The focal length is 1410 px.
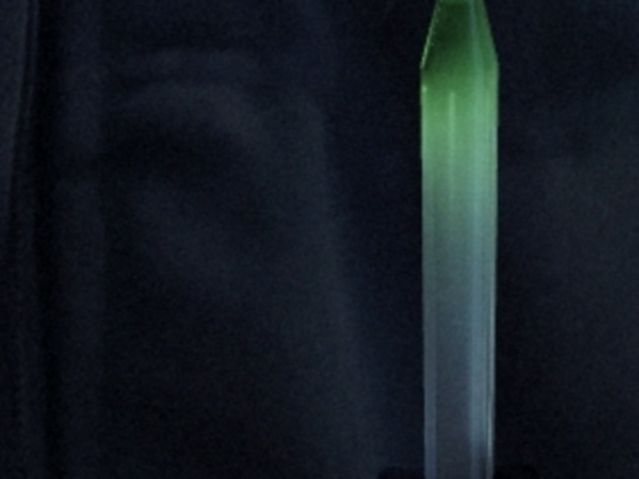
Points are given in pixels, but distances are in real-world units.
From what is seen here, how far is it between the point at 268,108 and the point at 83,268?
33 millimetres

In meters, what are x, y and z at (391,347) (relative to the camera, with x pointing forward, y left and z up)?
(0.190, -0.010, -0.015)

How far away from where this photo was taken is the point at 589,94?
0.549ft

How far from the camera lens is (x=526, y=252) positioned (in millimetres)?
174

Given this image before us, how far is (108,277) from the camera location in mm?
194

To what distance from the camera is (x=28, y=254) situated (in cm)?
18.8

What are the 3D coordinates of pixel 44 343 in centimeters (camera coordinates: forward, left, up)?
(19.4, 3.7, -1.4)

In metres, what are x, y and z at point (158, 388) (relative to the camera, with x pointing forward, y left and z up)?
(0.200, 0.023, -0.021)

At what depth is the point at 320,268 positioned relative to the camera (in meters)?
0.191

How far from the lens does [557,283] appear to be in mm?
175

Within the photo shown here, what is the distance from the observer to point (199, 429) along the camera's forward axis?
7.95 inches

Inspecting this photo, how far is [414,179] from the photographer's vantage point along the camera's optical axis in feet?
0.585

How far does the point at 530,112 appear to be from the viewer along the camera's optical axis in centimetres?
16.8

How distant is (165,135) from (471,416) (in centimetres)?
6.3
